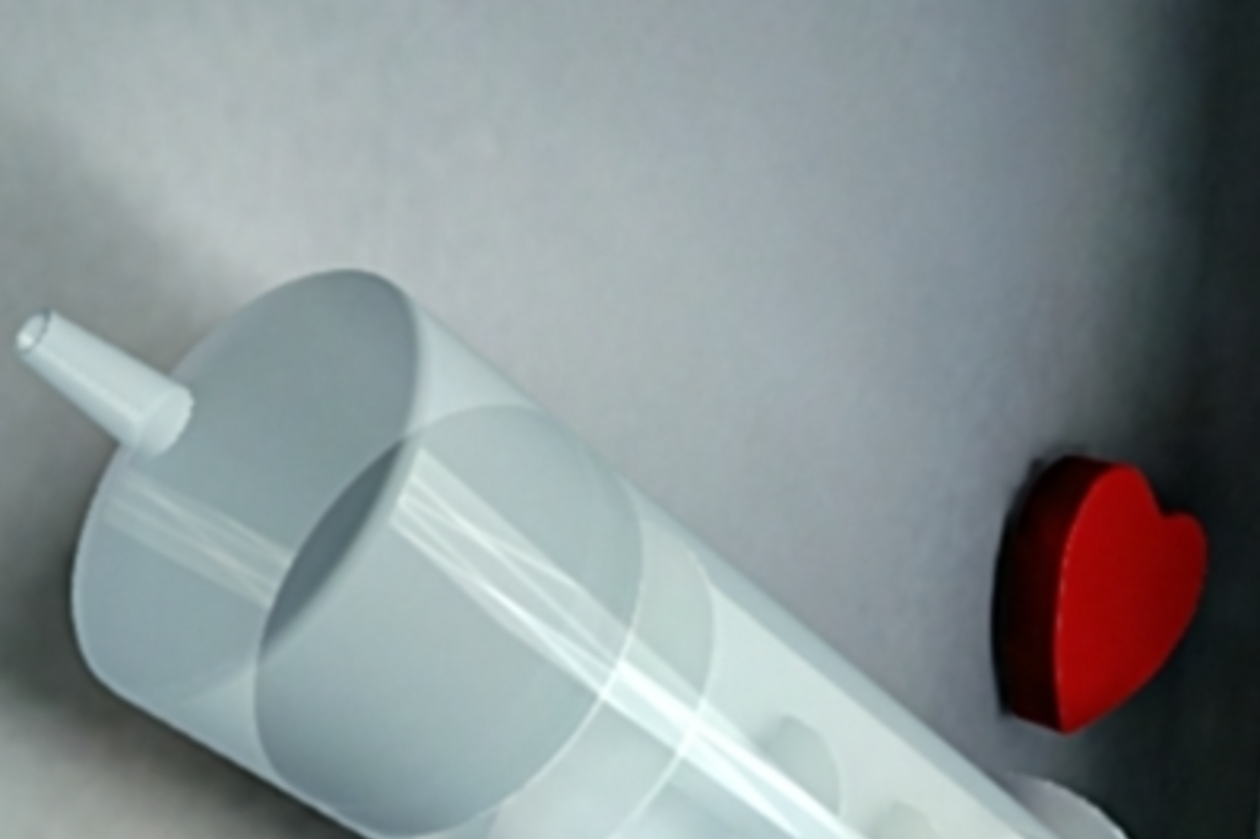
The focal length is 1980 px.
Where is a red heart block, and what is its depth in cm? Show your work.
Pixel: (1074, 584)
Endpoints: (1051, 730), (1137, 471)
Apparent span = √((1137 − 1051)² + (730 − 471)²) = 273 px
True span ≈ 5.9 cm
Depth = focal length × true span ÷ apparent span = 1980 × 5.9 ÷ 273 = 42.8 cm
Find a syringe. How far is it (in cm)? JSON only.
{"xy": [333, 441], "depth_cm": 24.8}
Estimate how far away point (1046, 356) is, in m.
0.422
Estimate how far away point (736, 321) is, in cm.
36.5
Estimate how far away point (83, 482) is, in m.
0.294
